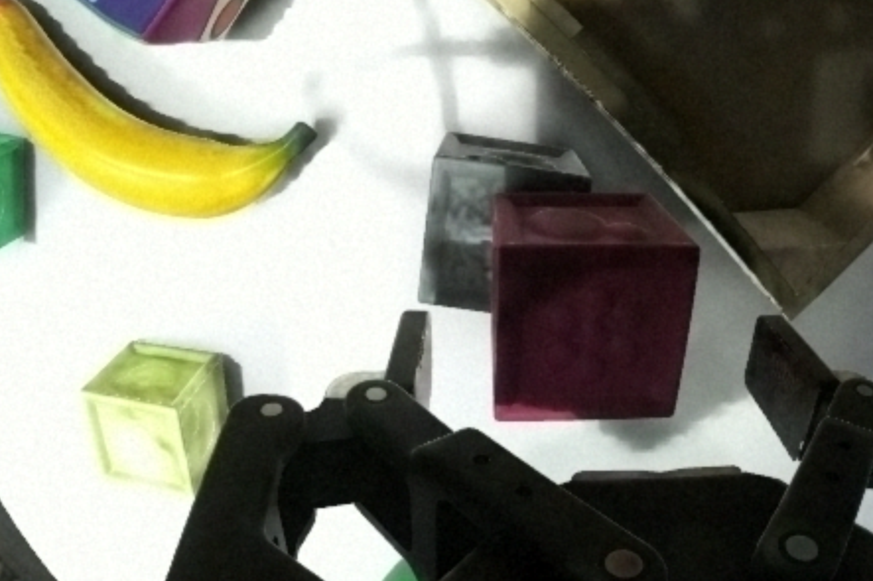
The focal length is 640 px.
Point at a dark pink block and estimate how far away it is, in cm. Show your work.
Location: (590, 278)
Edges: (491, 307), (693, 307)
Size in pixels = 693 - 491 = 202 px
Physical size: about 5.5 cm
Depth = focal length * physical size / size in pixels = 640 * 5.5 / 202 = 17.4 cm
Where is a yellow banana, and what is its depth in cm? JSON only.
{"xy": [162, 188], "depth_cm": 23.9}
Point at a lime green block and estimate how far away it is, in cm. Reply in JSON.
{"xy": [148, 396], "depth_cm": 26.3}
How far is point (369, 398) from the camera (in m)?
0.112
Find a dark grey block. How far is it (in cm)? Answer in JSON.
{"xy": [446, 280], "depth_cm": 22.5}
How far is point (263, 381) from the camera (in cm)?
30.6
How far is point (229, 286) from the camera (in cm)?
29.0
